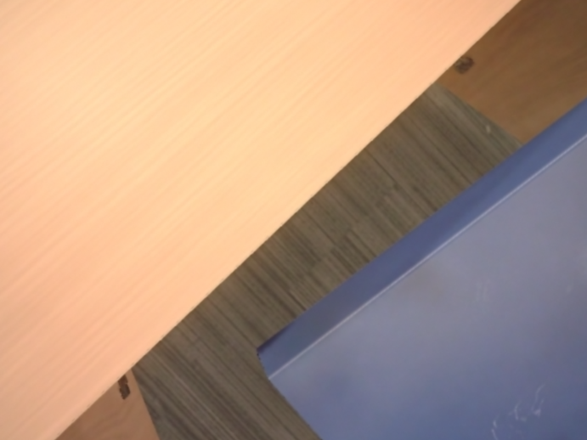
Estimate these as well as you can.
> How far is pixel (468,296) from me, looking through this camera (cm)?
35.7
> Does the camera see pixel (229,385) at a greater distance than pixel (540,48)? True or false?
True
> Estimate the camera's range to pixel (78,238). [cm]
27.1
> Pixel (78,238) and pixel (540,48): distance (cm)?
87.5
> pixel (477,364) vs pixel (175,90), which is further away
pixel (477,364)
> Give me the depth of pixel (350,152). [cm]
29.2
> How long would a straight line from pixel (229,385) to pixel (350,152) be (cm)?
93.1
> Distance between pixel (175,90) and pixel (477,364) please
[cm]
26.1
